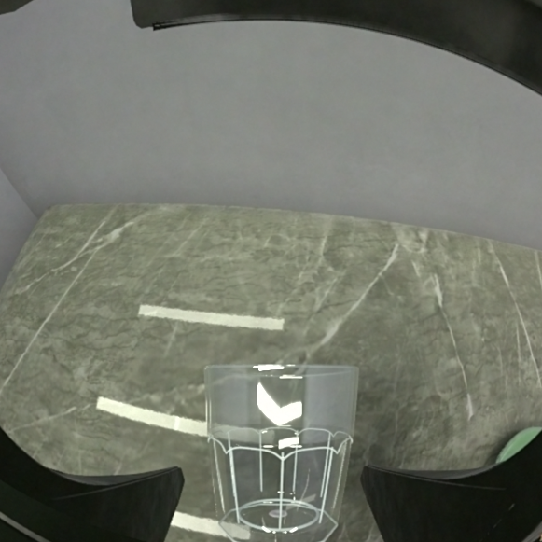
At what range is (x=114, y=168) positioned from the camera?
0.23 meters

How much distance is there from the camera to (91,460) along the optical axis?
0.14m

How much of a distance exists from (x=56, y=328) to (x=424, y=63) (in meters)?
0.35

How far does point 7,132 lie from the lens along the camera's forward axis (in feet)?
0.60

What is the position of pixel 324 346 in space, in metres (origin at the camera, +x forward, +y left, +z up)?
(0.195, -0.038, -0.054)

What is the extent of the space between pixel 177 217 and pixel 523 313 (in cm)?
36.6

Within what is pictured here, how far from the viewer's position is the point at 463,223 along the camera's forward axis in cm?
24.2

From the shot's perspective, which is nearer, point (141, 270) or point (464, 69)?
point (464, 69)

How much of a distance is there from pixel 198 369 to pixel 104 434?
9.1 centimetres

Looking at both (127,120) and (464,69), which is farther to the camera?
(127,120)

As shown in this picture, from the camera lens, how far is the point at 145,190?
0.26m

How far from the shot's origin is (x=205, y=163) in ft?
0.74

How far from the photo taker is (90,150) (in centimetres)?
21.5

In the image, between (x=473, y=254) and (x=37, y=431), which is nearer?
(x=37, y=431)

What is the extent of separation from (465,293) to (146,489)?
0.891ft

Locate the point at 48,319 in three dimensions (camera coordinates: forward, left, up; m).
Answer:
(0.202, 0.207, -0.045)

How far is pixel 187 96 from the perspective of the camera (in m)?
0.17
